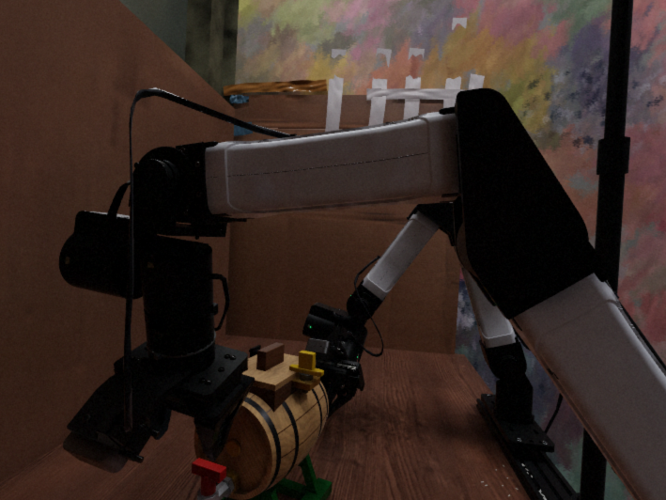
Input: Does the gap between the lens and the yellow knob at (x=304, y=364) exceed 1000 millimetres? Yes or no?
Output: no
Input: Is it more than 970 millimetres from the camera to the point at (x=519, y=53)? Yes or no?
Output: yes
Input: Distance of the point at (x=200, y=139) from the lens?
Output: ~1052 millimetres
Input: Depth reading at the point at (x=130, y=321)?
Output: ~211 millimetres
